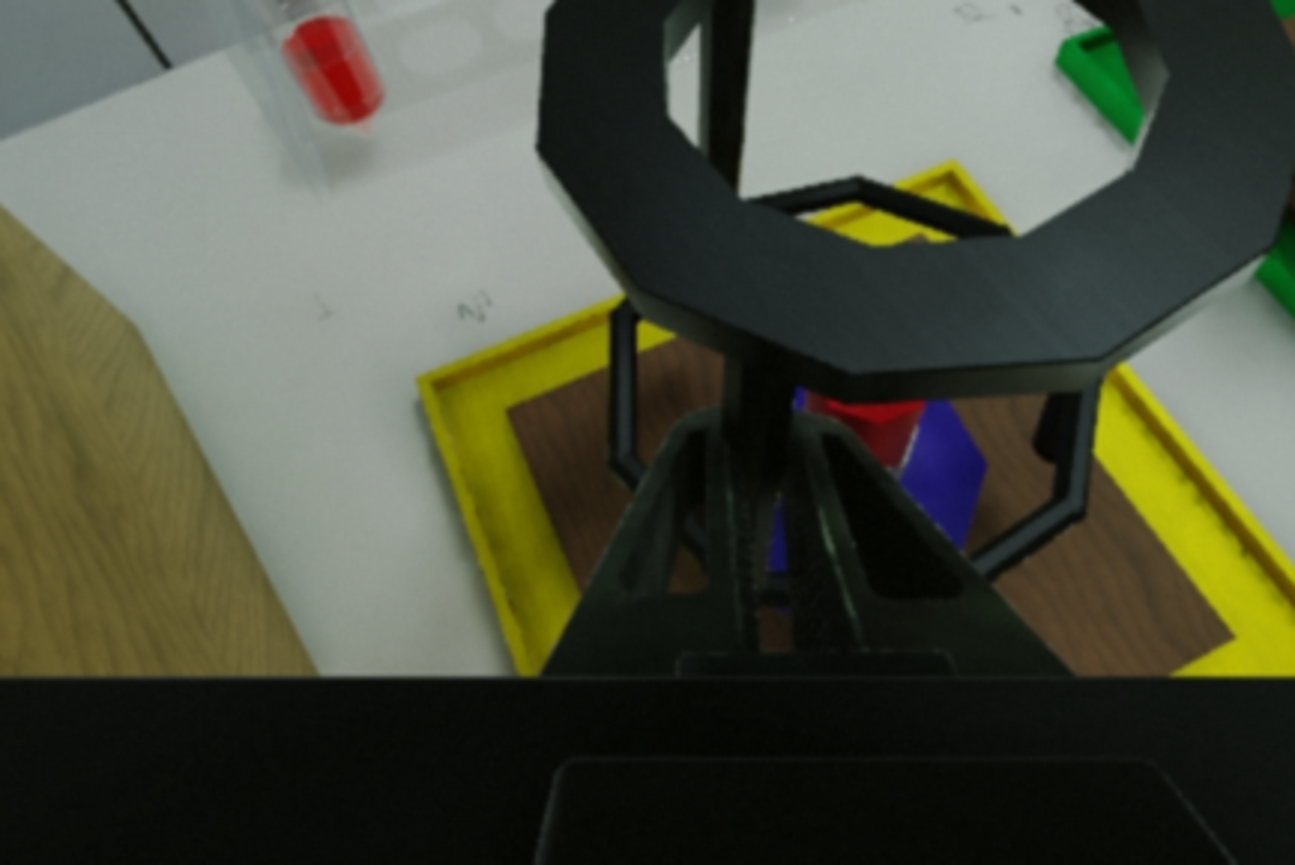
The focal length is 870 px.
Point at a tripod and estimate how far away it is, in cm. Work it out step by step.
Pixel: (752, 285)
Endpoints: (598, 257), (1268, 257)
Size in pixels = 1268 - 598 = 670 px
Actual size ≈ 7.1 cm
Distance from the camera = focal length * actual size / size in pixels = 870 * 7.1 / 670 = 9.2 cm
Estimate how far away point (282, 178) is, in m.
0.333
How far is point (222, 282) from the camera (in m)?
0.310
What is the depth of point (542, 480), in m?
0.257
